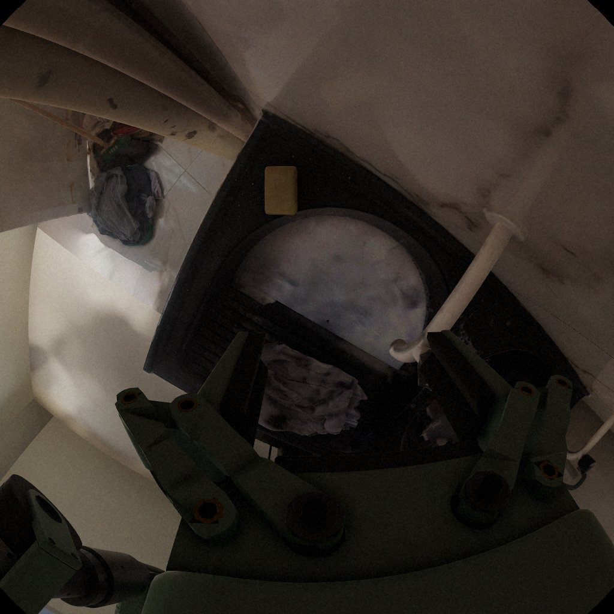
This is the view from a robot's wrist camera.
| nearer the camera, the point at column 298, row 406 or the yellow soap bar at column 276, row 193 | the yellow soap bar at column 276, row 193 |
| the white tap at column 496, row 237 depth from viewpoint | 18.3 cm |
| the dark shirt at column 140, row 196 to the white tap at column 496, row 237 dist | 139.9 cm |
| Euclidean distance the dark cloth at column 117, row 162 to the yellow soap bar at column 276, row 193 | 118.5 cm |
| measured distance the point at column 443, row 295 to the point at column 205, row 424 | 51.8 cm |
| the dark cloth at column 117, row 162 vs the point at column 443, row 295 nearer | the point at column 443, row 295 |
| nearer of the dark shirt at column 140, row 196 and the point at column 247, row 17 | the point at column 247, row 17 |
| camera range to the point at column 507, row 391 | 7.7 cm |
